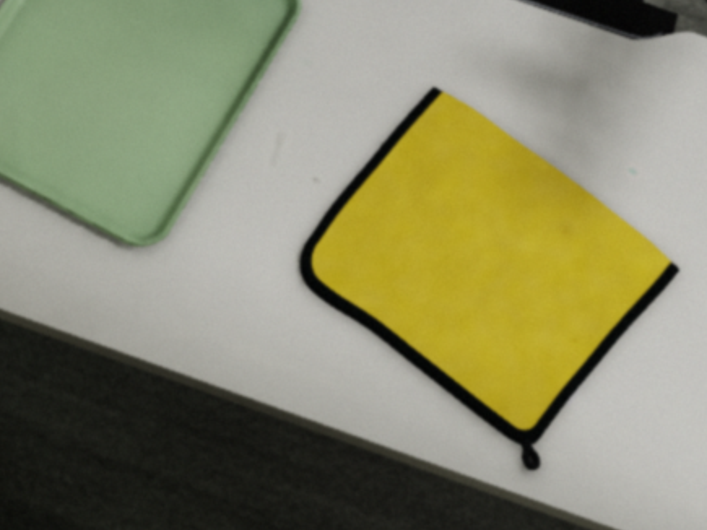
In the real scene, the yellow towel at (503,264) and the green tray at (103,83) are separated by 0.4 metres, point to point.
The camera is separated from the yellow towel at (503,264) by 2.8 metres.
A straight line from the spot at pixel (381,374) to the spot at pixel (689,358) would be 0.3 metres long.
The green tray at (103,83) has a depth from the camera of 2.8 metres.
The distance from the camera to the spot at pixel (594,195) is 2.9 metres.
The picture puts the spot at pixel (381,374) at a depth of 2.7 metres.
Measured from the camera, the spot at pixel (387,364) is 2.7 metres away.
